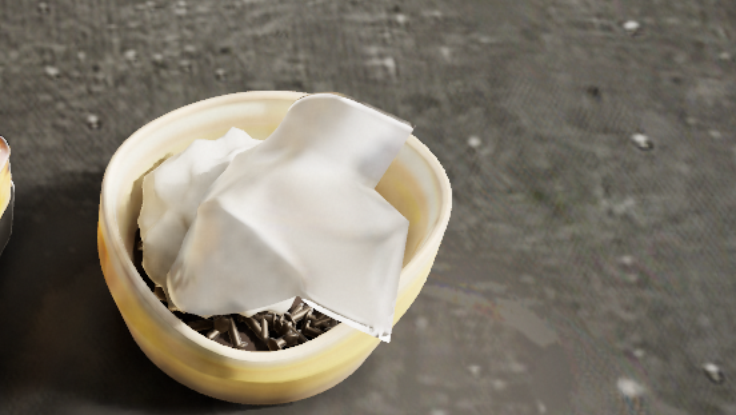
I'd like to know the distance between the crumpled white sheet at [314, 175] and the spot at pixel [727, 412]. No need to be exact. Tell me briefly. Best guess: 20 centimeters.
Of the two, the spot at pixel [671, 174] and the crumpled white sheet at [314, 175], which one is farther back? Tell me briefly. That's the spot at pixel [671, 174].
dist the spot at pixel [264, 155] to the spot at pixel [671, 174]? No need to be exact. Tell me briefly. Looks like 21 centimeters.
